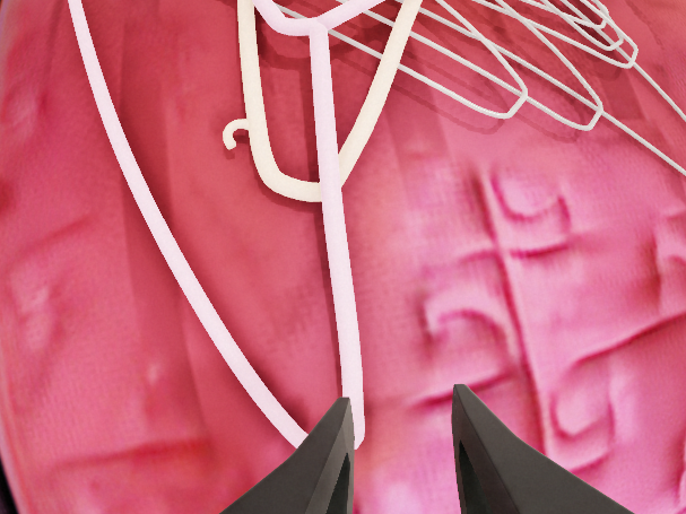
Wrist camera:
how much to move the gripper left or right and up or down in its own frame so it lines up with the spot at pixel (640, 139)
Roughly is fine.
6 inches right, then 2 inches up

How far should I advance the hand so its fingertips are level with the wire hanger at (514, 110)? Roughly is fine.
5 inches

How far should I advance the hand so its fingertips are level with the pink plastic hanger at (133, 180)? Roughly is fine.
4 inches

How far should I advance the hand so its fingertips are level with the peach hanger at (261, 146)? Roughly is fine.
4 inches

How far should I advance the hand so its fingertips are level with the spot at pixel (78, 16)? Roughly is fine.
6 inches

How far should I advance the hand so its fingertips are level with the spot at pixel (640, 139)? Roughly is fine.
6 inches

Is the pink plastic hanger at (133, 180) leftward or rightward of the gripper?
Left

